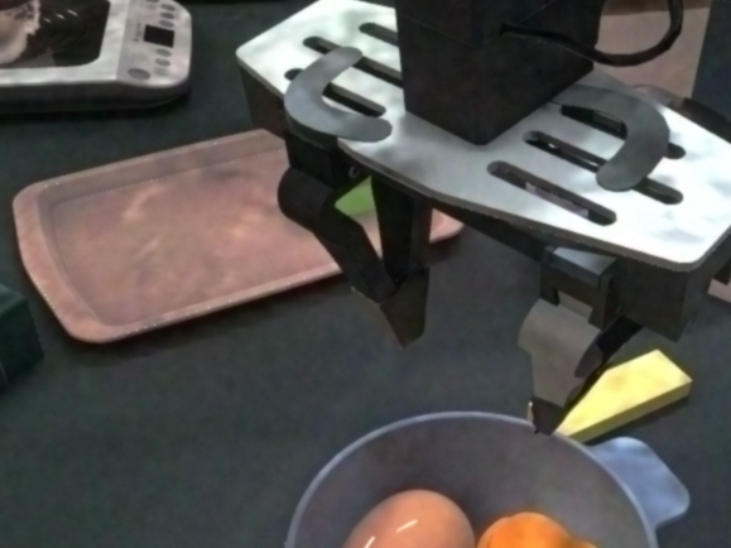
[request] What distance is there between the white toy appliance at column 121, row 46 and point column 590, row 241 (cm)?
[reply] I get 50.3 centimetres.
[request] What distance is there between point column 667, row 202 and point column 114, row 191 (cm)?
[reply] I get 39.4 centimetres.
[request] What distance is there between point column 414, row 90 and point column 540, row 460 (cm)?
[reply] I get 16.4 centimetres.
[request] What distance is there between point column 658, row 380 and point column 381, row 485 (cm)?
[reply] I get 15.0 centimetres.
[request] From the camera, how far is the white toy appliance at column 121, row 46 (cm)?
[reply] Roughly 64.7 centimetres.
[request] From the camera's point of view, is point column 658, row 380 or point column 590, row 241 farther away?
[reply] Point column 658, row 380 sits farther back.
